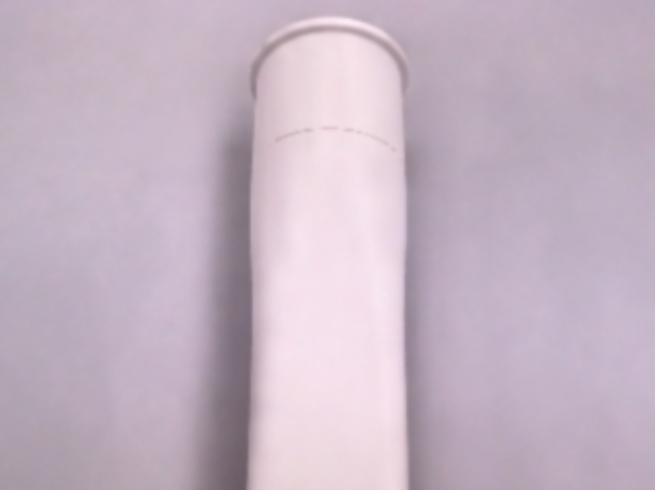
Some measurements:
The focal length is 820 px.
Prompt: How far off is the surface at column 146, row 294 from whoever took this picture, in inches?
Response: approx. 4.9 in

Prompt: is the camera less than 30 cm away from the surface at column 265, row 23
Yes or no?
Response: yes

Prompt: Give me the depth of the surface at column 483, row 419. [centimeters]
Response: approx. 11.7 cm

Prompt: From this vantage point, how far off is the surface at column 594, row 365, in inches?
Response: approx. 4.8 in

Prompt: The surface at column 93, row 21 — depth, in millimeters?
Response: approx. 158 mm

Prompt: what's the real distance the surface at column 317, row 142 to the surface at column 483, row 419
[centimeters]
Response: approx. 4.6 cm

